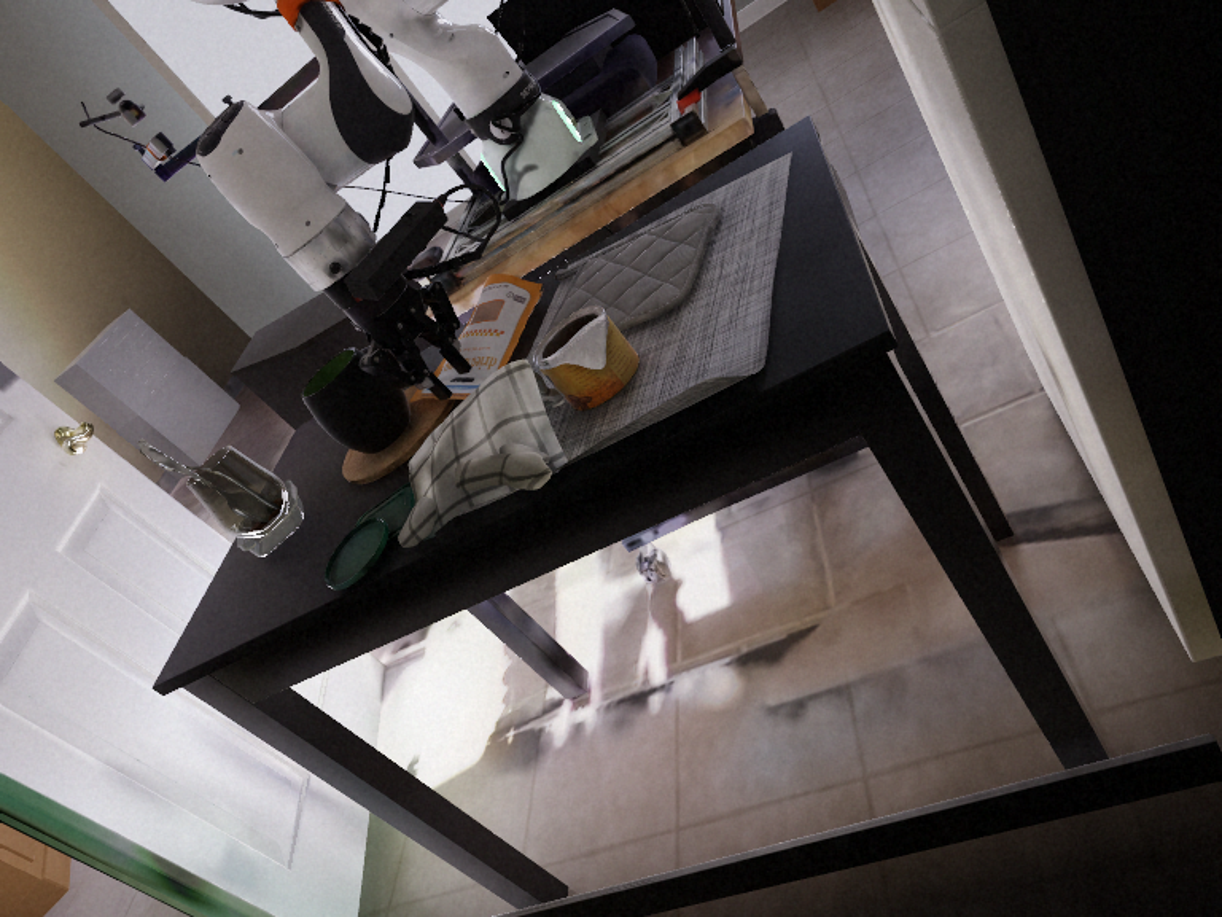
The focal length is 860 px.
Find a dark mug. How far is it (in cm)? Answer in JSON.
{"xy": [357, 409], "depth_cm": 101.3}
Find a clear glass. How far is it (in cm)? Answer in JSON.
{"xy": [242, 500], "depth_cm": 103.5}
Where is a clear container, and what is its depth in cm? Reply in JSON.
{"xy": [280, 524], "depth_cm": 106.4}
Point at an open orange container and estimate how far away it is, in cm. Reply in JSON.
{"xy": [595, 382], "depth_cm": 81.4}
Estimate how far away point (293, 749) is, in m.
1.094
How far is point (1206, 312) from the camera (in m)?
0.752
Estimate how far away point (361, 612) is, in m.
0.918
